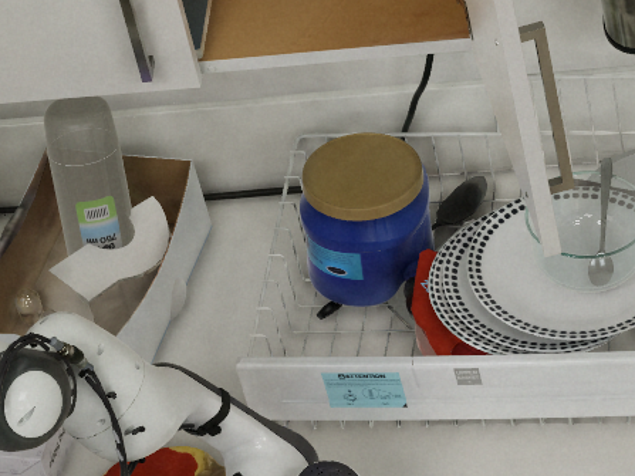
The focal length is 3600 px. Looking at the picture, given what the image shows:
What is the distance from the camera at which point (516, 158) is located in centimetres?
388.0

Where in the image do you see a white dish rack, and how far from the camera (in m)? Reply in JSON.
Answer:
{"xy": [600, 392], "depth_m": 4.237}

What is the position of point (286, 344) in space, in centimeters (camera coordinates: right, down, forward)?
(-3.9, 13.3, 449.5)

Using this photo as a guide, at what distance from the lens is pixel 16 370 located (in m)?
3.62

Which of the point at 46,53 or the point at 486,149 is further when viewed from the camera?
the point at 486,149

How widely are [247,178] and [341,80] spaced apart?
20.7 centimetres

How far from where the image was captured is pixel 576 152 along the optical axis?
4.62 meters

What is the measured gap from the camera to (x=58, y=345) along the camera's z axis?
3.66m

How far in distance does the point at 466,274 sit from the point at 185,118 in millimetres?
459

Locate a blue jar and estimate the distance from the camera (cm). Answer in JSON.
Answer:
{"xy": [337, 267], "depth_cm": 446.6}

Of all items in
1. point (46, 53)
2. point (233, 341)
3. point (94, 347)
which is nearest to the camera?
point (94, 347)

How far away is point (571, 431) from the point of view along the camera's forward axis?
14.138ft

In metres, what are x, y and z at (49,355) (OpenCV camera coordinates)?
(-0.273, 0.120, 3.664)

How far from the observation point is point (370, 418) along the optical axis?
433.0 centimetres

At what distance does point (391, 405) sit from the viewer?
430.4cm

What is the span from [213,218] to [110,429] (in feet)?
3.13

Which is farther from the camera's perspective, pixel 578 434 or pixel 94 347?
pixel 578 434

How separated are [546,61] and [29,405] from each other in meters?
0.64

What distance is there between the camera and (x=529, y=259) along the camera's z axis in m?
4.40
